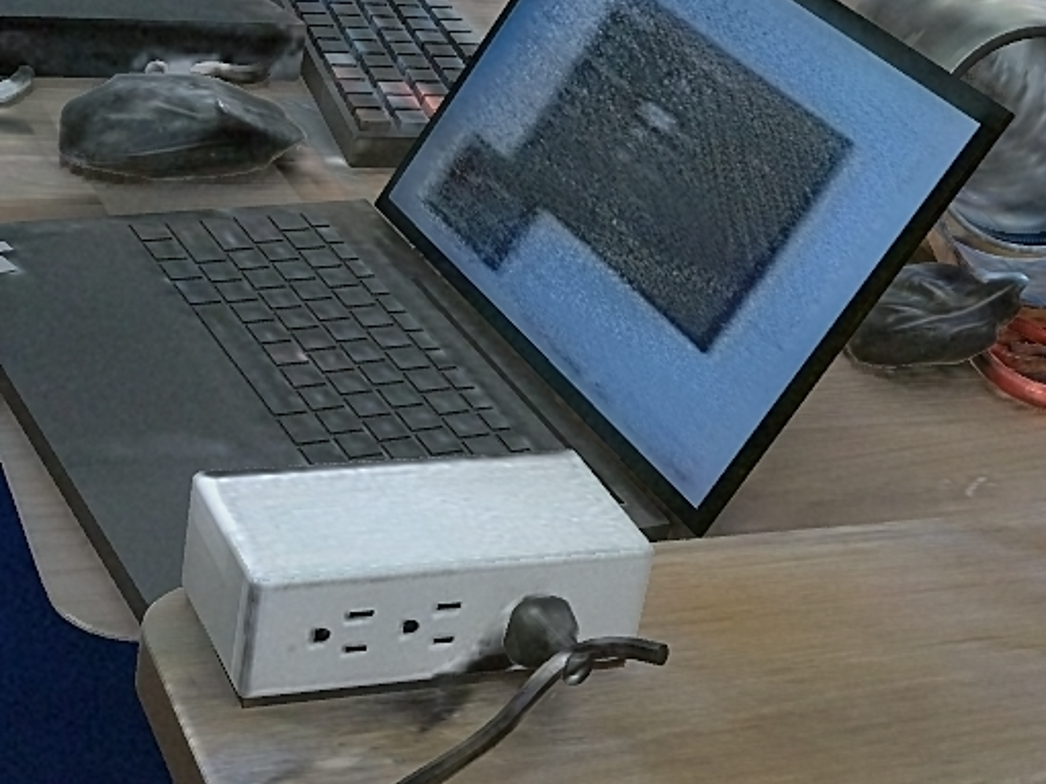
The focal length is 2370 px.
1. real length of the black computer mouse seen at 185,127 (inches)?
Around 4.8 inches
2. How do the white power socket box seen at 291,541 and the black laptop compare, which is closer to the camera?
The white power socket box
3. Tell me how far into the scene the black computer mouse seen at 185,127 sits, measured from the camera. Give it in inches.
Around 46.0 inches
